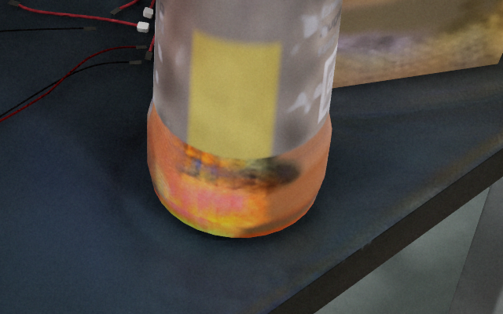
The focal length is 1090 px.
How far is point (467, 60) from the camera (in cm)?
46.0
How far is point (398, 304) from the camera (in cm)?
130.5
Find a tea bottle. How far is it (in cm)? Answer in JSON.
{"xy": [207, 101], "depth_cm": 33.7}
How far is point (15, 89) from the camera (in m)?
0.433
